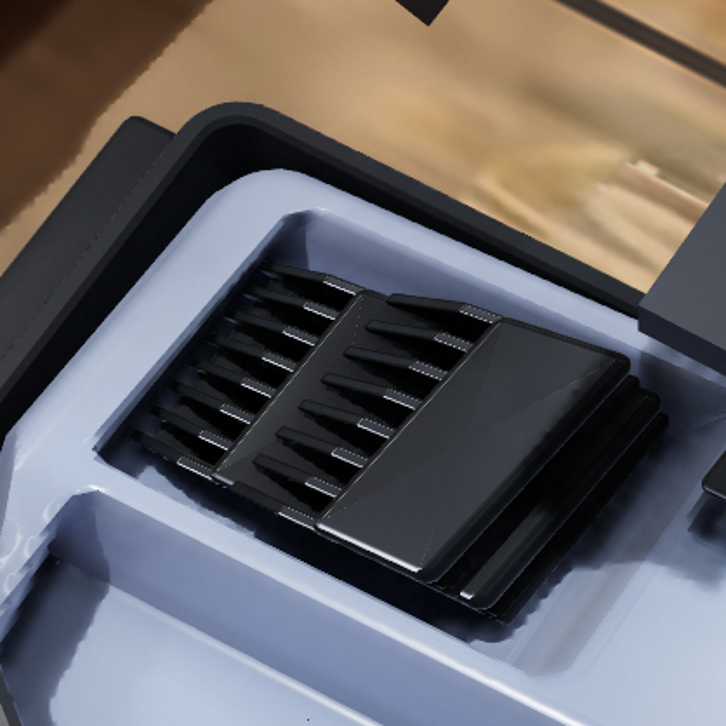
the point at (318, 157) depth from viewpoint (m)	0.546
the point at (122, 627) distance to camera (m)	0.523
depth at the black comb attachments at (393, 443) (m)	0.500
